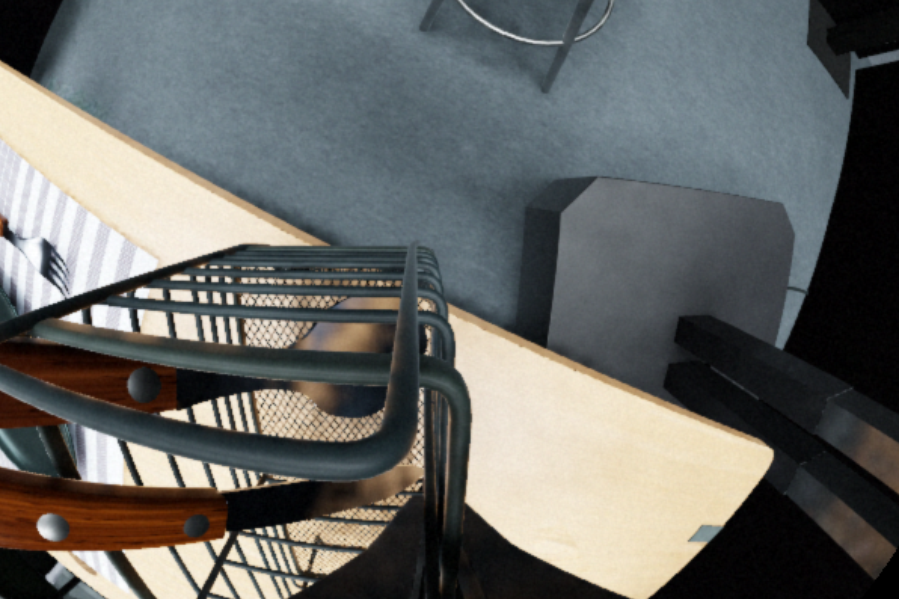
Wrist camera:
The lateral and vertical move bringing the gripper in line with the fork is 9.7 in to the left and 2.4 in up.
Projected onto the approach axis, the distance from the fingertips to the fork comes to 3.6 in.
